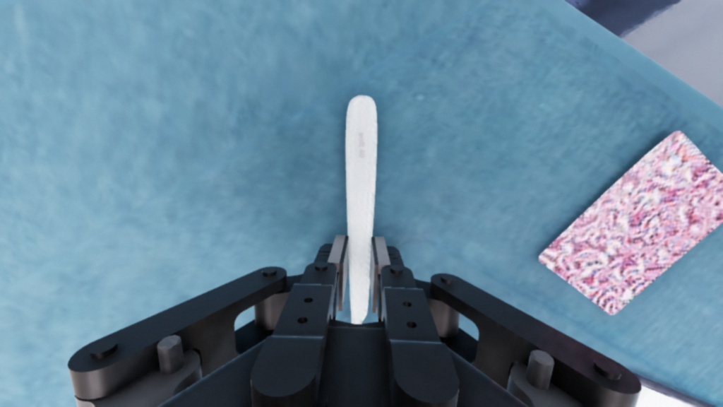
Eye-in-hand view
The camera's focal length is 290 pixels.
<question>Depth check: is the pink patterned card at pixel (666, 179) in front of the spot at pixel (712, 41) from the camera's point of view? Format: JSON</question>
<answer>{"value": true}</answer>
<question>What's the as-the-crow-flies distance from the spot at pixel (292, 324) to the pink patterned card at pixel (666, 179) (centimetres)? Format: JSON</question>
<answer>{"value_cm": 18.9}</answer>
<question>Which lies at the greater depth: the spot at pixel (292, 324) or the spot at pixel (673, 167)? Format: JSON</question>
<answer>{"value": "spot at pixel (673, 167)"}</answer>
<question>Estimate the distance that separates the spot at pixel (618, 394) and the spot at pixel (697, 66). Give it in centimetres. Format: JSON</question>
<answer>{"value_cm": 37.0}</answer>
